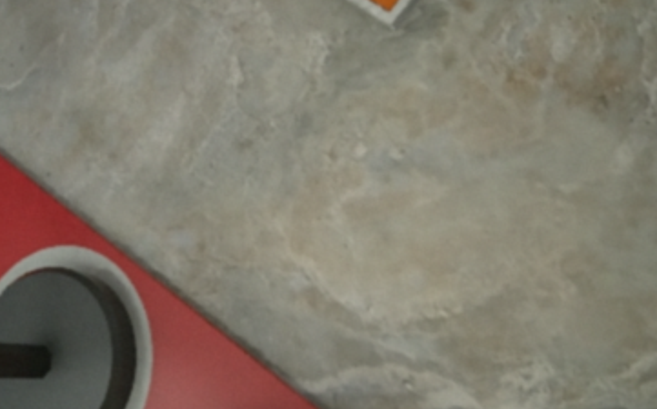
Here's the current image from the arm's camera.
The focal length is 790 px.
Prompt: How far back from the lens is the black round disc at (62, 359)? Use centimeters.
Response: Around 34.4 centimeters.

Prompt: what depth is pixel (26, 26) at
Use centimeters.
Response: Around 42.1 centimeters.

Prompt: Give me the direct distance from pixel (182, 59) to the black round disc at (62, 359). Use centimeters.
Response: Around 15.0 centimeters.

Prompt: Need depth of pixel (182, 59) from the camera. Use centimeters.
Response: Around 37.5 centimeters.

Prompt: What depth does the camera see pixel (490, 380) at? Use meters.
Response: Around 0.291 meters.

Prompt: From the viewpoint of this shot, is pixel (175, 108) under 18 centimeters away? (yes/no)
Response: No.

